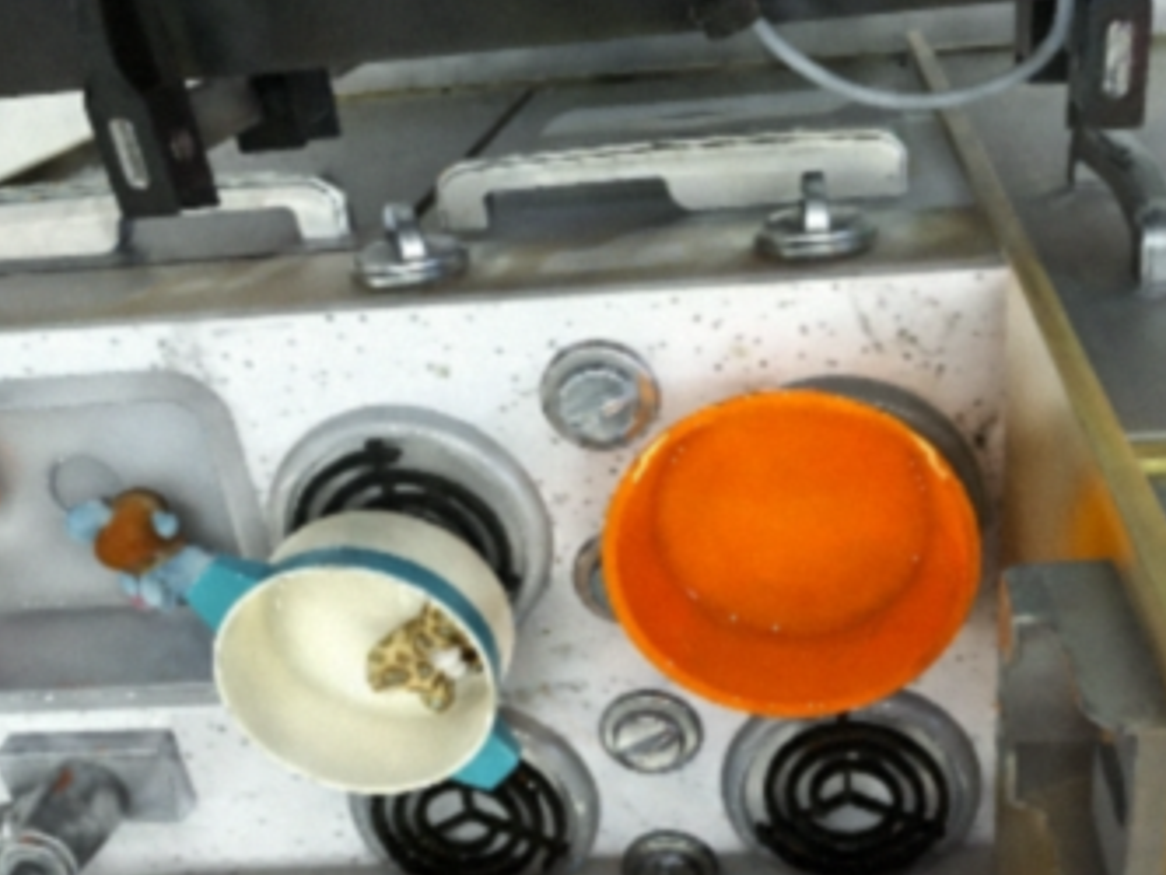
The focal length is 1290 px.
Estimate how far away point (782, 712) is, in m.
0.581
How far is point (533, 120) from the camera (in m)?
0.925
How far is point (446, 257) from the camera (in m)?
0.591
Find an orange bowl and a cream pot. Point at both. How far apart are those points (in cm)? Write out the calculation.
Orange bowl: pixel (793, 547), depth ~ 58.6 cm
Cream pot: pixel (306, 673), depth ~ 62.9 cm
Difference in the image plane ~ 24.3 cm
Depth difference = 62.9 - 58.6 = 4.3 cm
Distance = sqrt(difference in the image plane**2 + depth difference**2) = sqrt(24.3**2 + 4.3**2) = 24.7 cm
